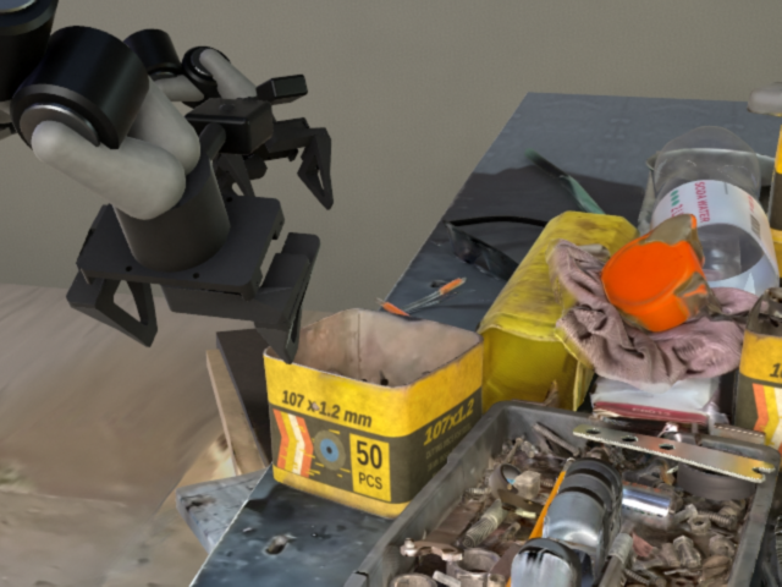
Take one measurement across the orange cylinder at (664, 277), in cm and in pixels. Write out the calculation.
True size ~ 9.1 cm
Edge pixels: (608, 299), (704, 263)
Apparent size = sqrt((704 - 608)**2 + (299 - 263)**2) = 103 px
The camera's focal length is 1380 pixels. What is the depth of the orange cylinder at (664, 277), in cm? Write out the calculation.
Distance = focal length * true size / apparent size = 1380 * 9.1 / 103 = 121.9 cm
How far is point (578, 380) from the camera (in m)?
1.122
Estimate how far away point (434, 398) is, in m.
1.020
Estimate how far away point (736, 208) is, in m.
1.234
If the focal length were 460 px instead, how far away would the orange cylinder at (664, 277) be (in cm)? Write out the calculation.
Distance = focal length * true size / apparent size = 460 * 9.1 / 103 = 40.6 cm
